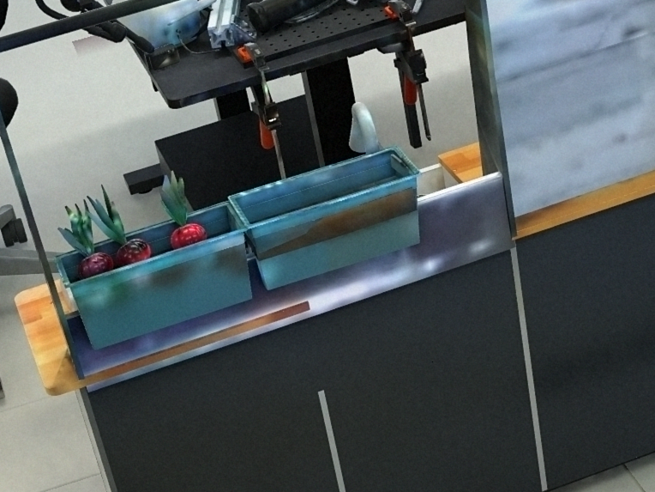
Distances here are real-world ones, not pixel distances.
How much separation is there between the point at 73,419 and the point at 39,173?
1.10 meters

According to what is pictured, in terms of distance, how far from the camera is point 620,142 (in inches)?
96.90

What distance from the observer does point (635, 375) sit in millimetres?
2652

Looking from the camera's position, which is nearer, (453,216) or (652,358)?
(453,216)

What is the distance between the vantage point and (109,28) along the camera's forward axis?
2.72 metres

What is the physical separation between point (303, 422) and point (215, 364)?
18.9cm

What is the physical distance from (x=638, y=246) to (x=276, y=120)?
25.07 inches

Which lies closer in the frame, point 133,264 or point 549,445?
point 133,264

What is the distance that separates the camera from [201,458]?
2443 millimetres

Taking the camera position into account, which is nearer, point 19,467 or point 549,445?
point 549,445

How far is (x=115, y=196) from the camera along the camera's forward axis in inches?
156.53

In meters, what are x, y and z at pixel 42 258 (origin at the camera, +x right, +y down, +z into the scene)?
(-0.386, 0.017, 2.192)

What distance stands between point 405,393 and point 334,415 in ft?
0.39

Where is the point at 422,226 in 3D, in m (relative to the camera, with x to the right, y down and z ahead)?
(0.138, -0.029, 2.371)

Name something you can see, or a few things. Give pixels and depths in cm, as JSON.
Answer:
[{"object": "toy root vegetable", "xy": [82, 245], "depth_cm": 225.3}, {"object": "teal planter box", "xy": [355, 201], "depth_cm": 226.8}, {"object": "grey faucet spout", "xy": [357, 143], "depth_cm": 245.4}]

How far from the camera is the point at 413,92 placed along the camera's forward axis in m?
2.85

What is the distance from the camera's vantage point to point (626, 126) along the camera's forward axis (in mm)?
2451

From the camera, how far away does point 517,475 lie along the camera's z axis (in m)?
2.67
